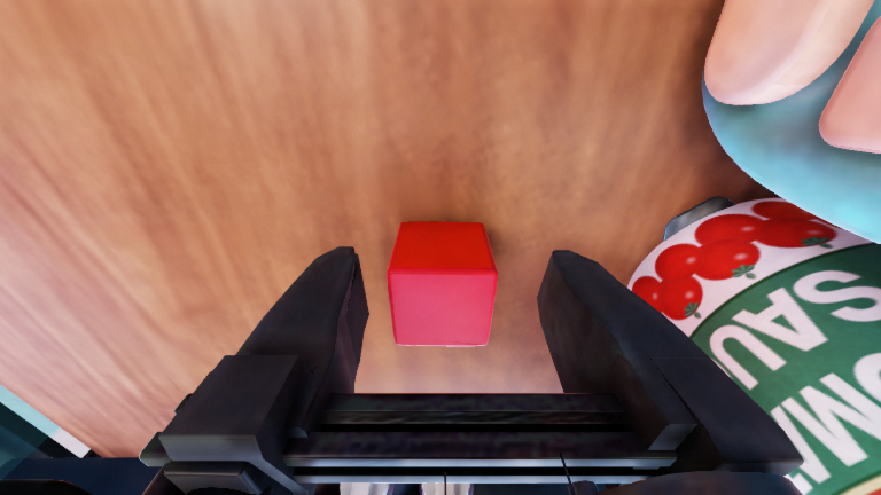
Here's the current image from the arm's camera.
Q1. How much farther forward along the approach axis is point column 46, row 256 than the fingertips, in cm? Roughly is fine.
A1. 2 cm.

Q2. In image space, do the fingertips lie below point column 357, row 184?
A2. Yes.

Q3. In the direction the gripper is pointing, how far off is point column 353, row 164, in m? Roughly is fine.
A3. About 0.02 m along the axis.

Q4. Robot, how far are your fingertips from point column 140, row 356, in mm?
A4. 162 mm in a straight line.

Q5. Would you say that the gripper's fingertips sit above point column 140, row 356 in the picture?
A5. Yes.

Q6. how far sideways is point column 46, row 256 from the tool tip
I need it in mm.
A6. From here, 152 mm to the left.

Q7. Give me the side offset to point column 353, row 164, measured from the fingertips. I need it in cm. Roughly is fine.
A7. 3 cm to the left, approximately.

